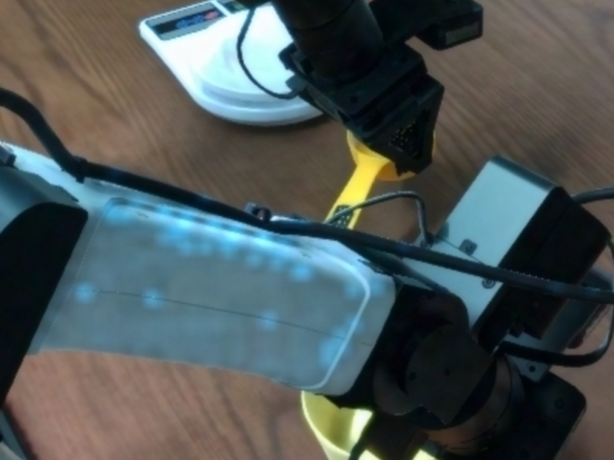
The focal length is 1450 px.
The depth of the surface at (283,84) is 119.9 cm.
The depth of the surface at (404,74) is 97.5 cm.
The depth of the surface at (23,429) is 96.4 cm.
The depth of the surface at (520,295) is 65.7 cm.
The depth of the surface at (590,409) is 94.7 cm.
